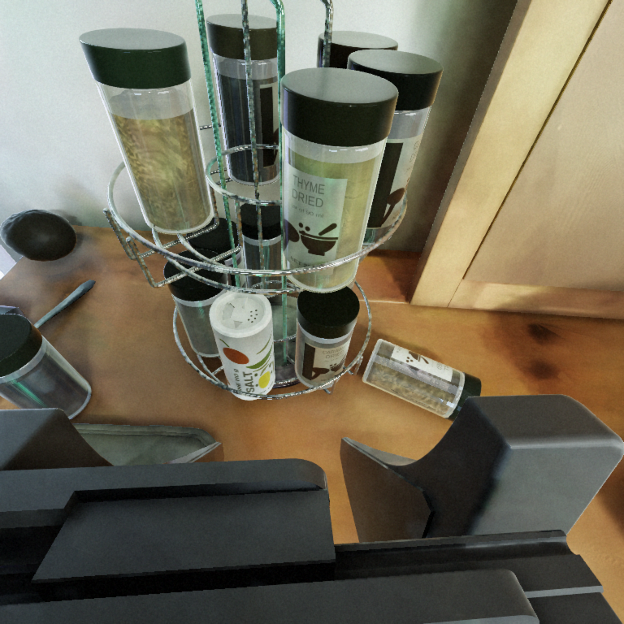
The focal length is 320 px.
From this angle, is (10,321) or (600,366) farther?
(600,366)

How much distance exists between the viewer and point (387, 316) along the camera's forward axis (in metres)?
0.363

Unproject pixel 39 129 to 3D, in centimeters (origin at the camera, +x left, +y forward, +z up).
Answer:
(28.6, 33.7, 19.2)

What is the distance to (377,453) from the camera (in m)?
0.111

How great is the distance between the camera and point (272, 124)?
0.705ft

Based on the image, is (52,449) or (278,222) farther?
(278,222)

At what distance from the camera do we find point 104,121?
328mm

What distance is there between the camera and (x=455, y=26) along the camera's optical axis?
261mm

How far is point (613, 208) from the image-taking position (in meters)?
0.278

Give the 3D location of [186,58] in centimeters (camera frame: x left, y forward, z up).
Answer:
(5.8, 14.8, 11.7)

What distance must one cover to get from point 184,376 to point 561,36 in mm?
372

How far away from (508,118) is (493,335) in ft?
0.702

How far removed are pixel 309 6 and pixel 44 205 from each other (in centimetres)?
38.8

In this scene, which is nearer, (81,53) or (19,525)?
(19,525)

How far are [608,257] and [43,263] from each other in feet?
2.011

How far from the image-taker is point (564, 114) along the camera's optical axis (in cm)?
22.9

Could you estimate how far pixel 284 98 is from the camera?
115mm
